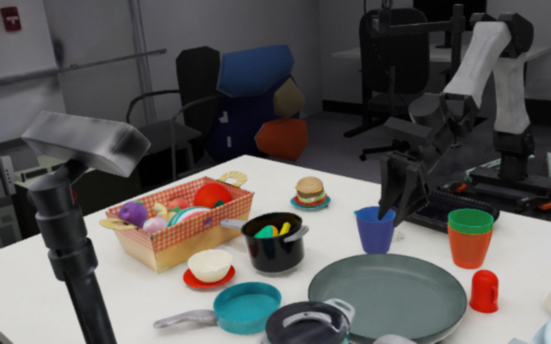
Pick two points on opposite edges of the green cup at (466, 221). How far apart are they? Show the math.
True size ≈ 8.3 cm
Edge pixels: (448, 221), (493, 221)
Apparent size = 493 - 448 = 45 px
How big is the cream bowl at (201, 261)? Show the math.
True size ≈ 8.4 cm
Edge pixels: (187, 265), (230, 265)
Apparent size = 230 - 187 = 43 px
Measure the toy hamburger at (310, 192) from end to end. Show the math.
True size ≈ 7.6 cm
Edge pixels: (308, 207), (313, 176)
Apparent size = √((313 - 308)² + (207 - 176)²) = 31 px
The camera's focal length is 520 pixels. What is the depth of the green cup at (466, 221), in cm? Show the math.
Depth = focal length · true size / apparent size = 520 · 8.3 / 45 = 95.9 cm
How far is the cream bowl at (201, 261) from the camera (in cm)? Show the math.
Depth = focal length · true size / apparent size = 520 · 8.4 / 43 = 101.6 cm
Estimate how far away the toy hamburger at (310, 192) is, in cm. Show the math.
Depth = focal length · true size / apparent size = 520 · 7.6 / 31 = 127.5 cm
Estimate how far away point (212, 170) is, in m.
1.569
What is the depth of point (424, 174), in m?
0.943
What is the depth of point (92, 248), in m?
0.481
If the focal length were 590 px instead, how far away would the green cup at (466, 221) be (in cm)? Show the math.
Depth = focal length · true size / apparent size = 590 · 8.3 / 45 = 108.8 cm
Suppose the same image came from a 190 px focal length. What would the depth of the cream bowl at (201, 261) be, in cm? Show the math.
Depth = focal length · true size / apparent size = 190 · 8.4 / 43 = 37.1 cm
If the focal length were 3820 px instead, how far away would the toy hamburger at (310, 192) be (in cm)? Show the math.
Depth = focal length · true size / apparent size = 3820 · 7.6 / 31 = 936.5 cm
